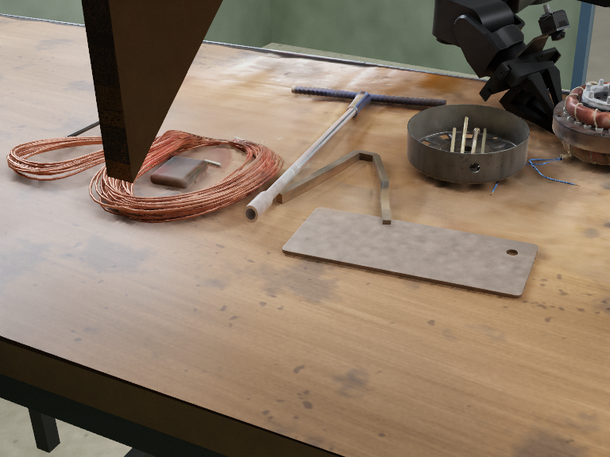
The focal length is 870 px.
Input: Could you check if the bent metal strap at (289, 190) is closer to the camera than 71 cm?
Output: no
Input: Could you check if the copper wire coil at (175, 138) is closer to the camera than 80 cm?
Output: no
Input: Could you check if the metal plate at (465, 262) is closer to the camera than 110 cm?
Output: yes
